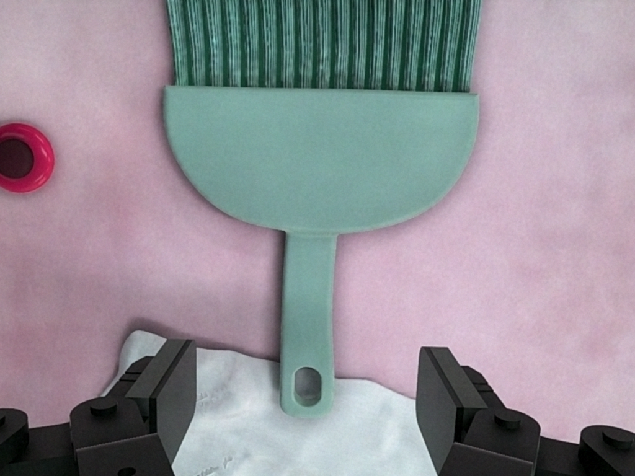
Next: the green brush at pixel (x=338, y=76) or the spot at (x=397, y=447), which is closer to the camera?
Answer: The green brush at pixel (x=338, y=76)
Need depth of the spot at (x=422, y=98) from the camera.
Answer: 0.210 m
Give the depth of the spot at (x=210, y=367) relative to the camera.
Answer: 0.234 m
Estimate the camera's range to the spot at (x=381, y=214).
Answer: 0.216 m
